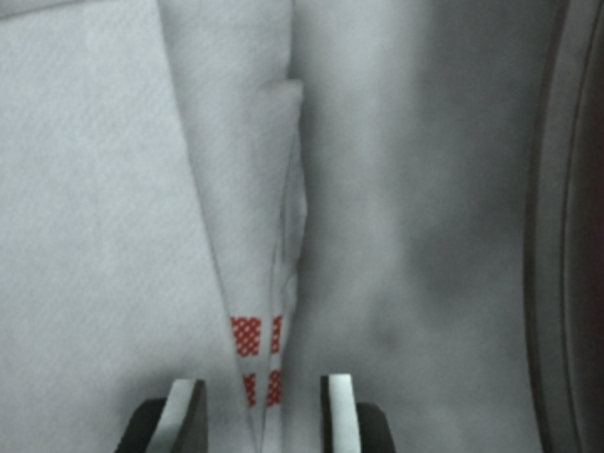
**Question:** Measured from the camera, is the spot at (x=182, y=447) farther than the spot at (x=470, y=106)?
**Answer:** nope

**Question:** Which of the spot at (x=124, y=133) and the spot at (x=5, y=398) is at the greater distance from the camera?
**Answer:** Farther: the spot at (x=5, y=398)

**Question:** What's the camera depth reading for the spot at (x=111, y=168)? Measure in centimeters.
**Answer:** Estimated at 14.4 cm.

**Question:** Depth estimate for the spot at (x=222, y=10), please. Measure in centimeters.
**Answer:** 14.4 cm from the camera.

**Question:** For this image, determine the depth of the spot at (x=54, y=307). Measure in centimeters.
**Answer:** Somewhere near 15.4 cm.

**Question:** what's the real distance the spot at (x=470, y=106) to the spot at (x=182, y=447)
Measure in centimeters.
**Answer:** The distance is about 9.6 cm.

